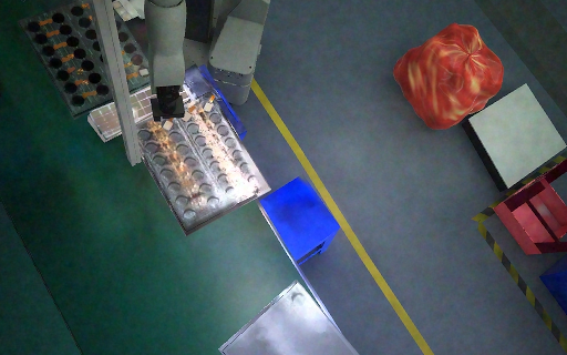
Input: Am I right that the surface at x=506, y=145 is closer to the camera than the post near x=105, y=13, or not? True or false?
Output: False.
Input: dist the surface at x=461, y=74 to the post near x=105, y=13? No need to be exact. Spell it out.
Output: Two hundred three centimetres.
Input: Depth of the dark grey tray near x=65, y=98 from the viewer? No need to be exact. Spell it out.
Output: One hundred sixty-five centimetres.
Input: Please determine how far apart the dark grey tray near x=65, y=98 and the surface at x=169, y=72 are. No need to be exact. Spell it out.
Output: Fifty-one centimetres.
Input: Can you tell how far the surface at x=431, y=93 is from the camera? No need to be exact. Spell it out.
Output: Two hundred fifty-nine centimetres.
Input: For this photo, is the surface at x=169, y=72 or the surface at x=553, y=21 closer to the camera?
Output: The surface at x=553, y=21.
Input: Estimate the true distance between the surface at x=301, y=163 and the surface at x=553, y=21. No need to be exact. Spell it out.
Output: Two hundred five centimetres.
